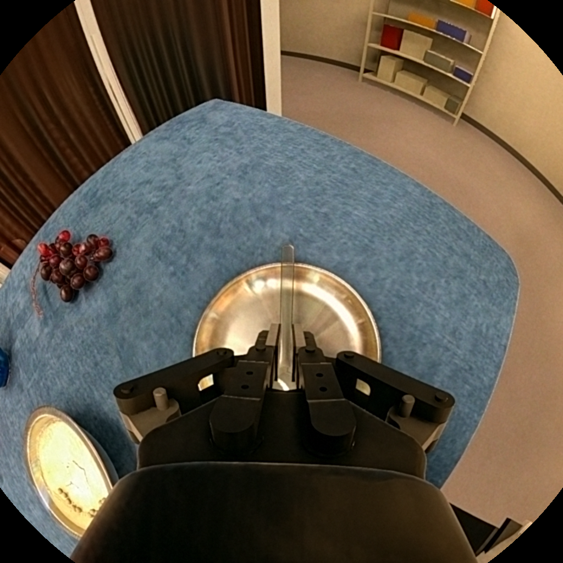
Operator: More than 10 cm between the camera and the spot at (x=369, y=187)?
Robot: yes
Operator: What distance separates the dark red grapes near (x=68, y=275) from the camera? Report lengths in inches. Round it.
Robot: About 7 in from the camera.
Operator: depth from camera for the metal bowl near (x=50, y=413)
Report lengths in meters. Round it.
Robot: 0.11 m from the camera.
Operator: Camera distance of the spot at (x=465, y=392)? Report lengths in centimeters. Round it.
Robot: Looks like 15 cm.
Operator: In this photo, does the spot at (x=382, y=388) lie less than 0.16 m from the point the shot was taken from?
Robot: yes
